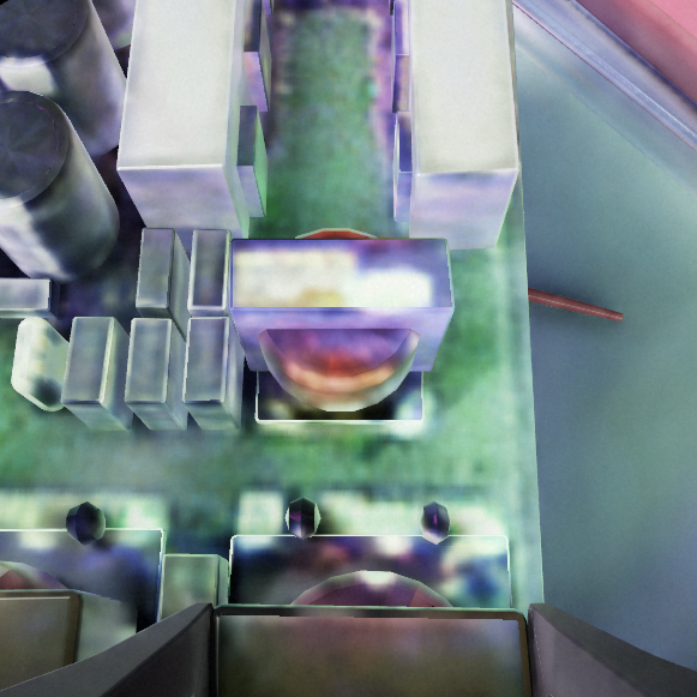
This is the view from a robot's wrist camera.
i need the depth for the surface at (601, 565)
Roughly 23.3cm
Which is nearer in depth, the surface at (317, 289) or the surface at (427, 446)?
The surface at (317, 289)
Is the separation between the surface at (47, 449) and the camera under 8cm? (Y/N)
N
The surface at (356, 172) vs the surface at (144, 133): is the first one farther from the camera? (Y/N)
Y
How far away does the surface at (101, 95) sit from the point where this was shot?
Roughly 17.7cm
Please give distance of the surface at (317, 289) from the surface at (47, 449).
Roughly 6.9cm
